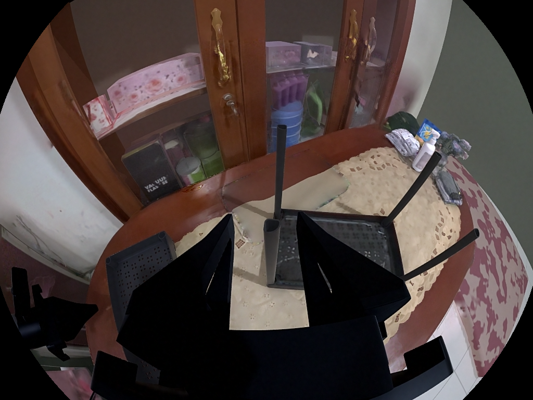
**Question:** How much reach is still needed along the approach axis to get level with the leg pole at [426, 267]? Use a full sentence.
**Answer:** Along the tool axis, the leg pole at [426, 267] sits beyond the tool tip by 20 mm.

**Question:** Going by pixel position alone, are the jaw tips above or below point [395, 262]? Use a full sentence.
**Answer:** In the image, the jaw tips are above point [395, 262].

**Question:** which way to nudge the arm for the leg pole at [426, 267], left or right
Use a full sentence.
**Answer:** To bring the tool in line with the leg pole at [426, 267], nudge it right.

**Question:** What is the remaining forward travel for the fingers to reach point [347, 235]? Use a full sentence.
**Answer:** Counting only the direction the gripper points, point [347, 235] is ahead of the jaw tips by 180 mm.

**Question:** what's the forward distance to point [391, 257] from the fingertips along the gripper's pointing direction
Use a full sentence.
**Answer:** Looking down the gripper's axis, the fingertips are behind point [391, 257] by 115 mm.

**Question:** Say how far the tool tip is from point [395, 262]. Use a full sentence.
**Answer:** From the fingertips, the distance to point [395, 262] comes to 385 mm.

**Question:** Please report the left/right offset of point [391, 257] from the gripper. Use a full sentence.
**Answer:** The left-right offset of point [391, 257] with respect to the end effector is 287 mm to the right.

